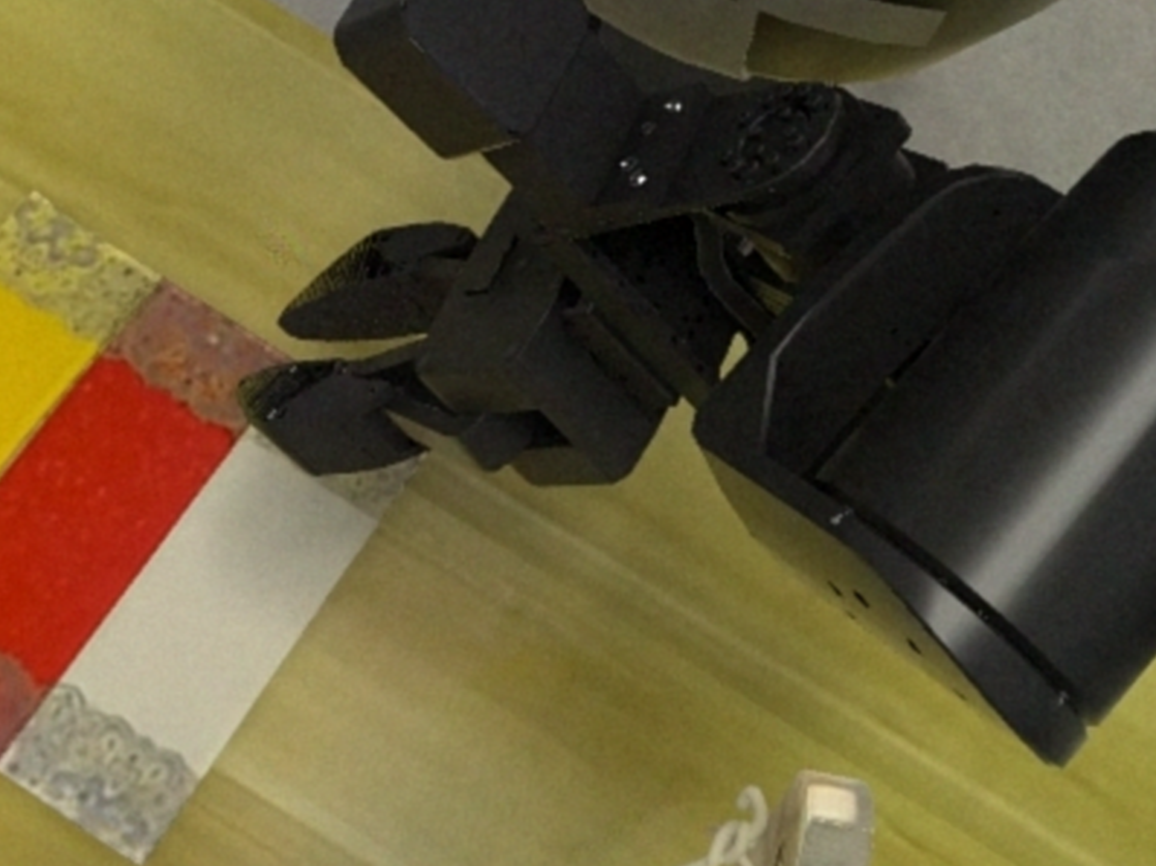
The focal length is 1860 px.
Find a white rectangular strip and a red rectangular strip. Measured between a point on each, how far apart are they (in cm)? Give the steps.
White rectangular strip: at (242, 608), depth ~ 76.1 cm
Red rectangular strip: at (88, 541), depth ~ 75.9 cm
Gap across the image ~ 6.8 cm
Depth gap = 76.1 - 75.9 = 0.2 cm
Distance = sqrt(gap across the image**2 + depth gap**2) = sqrt(6.8**2 + 0.2**2) = 6.8 cm
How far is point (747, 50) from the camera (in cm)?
55.1
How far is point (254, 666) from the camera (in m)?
0.75
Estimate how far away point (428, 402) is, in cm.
55.3
